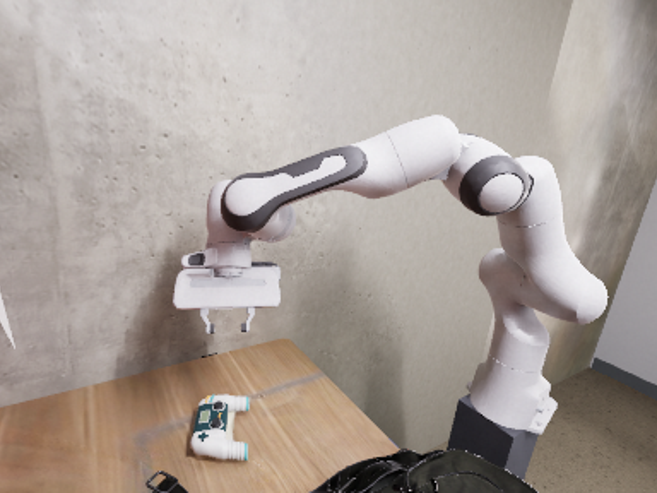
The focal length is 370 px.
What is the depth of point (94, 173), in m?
0.769
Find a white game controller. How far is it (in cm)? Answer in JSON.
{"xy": [206, 425], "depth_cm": 72.7}
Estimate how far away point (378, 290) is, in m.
1.312
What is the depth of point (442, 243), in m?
1.415
